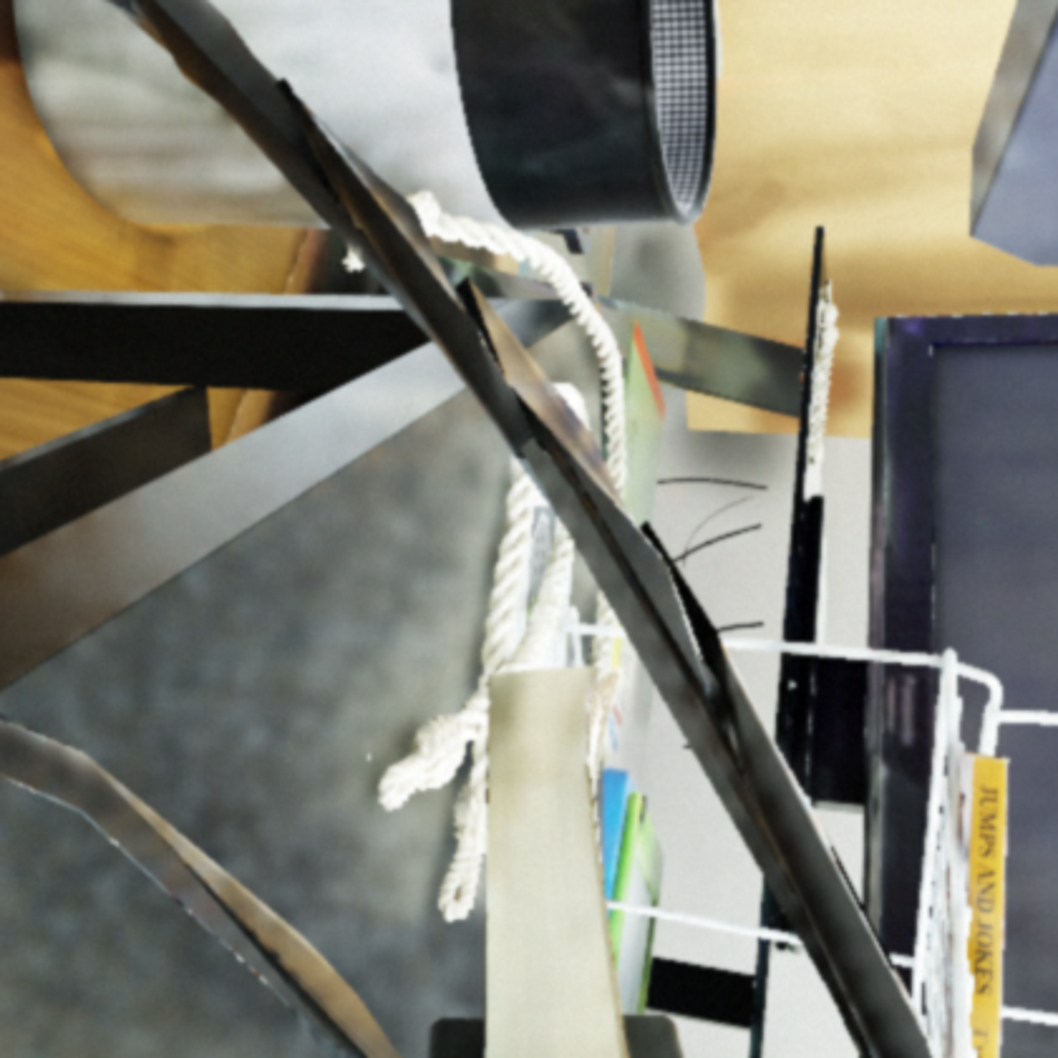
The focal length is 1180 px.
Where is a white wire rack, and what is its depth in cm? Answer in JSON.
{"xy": [961, 1036], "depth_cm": 38.4}
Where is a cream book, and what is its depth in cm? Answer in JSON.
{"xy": [563, 1036], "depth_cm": 11.9}
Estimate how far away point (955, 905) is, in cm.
42.5
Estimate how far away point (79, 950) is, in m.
0.243
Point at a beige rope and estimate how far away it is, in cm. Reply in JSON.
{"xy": [573, 288], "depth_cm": 59.1}
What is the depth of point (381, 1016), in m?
0.403
